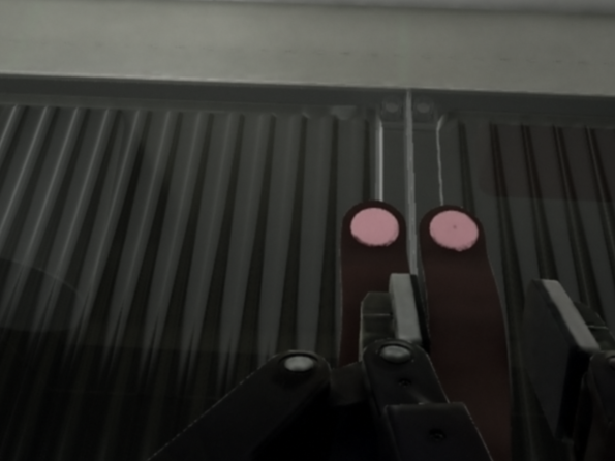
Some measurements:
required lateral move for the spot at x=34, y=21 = Left
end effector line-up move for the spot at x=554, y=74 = 46mm to the right, 49mm up
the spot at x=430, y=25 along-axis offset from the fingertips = 122mm
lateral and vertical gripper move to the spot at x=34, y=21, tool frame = 157mm to the left, 67mm up
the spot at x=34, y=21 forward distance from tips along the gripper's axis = 116mm
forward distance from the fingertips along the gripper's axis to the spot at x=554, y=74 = 102mm
